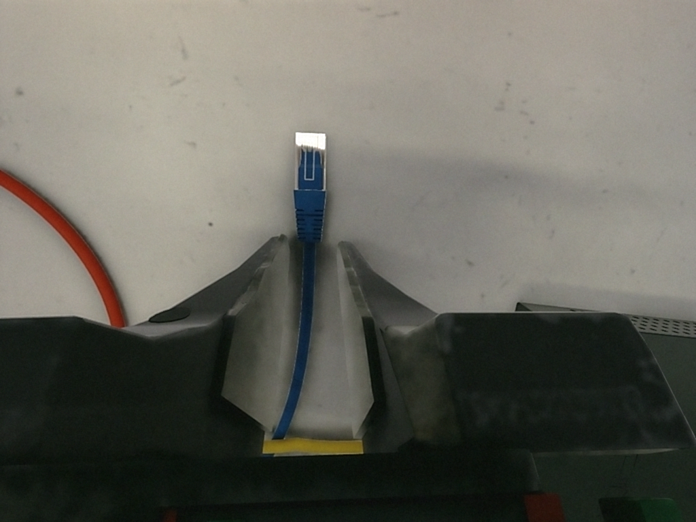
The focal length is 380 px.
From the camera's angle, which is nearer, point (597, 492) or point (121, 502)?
point (121, 502)

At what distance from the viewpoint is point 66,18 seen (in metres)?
0.141

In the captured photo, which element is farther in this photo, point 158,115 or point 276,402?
point 276,402

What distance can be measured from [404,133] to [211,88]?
0.079 m

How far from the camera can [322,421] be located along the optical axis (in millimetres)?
183

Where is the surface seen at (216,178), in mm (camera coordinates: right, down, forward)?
(-54, -34, 156)

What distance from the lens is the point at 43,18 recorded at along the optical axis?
14.1cm

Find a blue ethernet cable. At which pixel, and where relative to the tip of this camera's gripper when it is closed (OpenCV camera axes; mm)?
(300,374), offset (-7, 61, 26)

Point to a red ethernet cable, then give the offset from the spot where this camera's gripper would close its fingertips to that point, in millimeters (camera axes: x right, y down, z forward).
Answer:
(114, 315), offset (-85, 33, 18)

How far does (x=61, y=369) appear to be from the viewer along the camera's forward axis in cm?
3.3

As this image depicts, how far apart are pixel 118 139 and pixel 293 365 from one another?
0.120 metres

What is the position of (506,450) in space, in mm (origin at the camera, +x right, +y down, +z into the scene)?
(12, 15, 29)

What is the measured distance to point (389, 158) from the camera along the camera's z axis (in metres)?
0.157

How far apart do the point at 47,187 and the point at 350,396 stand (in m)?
0.147

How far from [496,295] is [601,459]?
82 millimetres

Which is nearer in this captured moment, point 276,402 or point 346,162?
point 346,162

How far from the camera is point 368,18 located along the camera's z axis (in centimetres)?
14.6

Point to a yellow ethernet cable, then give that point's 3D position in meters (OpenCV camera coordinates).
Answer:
(289,446), at (-0.026, 0.083, 0.170)

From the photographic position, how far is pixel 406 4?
145 millimetres

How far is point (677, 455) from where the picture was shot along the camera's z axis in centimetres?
16.5
